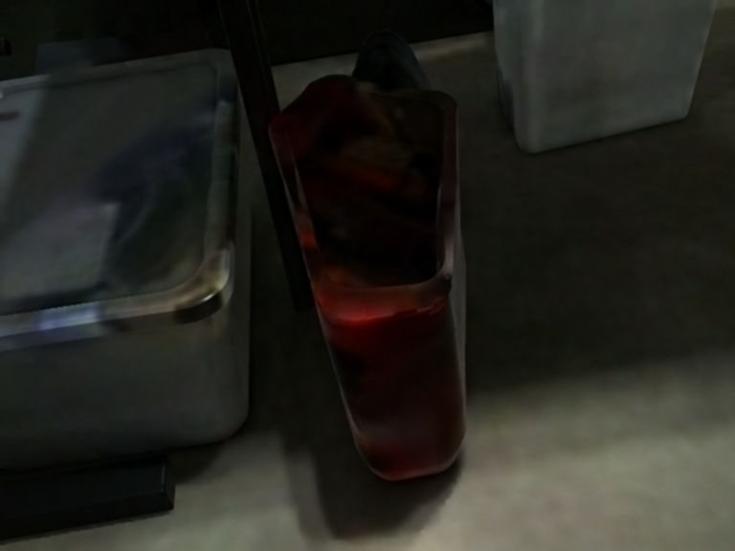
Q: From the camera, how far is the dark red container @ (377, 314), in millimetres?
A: 659 mm.
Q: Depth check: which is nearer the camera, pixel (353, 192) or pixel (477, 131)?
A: Pixel (353, 192).
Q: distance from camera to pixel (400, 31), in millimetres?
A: 1698 mm.
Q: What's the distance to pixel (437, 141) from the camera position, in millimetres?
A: 919 mm.
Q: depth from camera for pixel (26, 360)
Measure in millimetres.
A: 804 mm.
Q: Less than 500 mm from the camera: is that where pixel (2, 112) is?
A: Nope.
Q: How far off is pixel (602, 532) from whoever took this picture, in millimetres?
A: 814 mm.
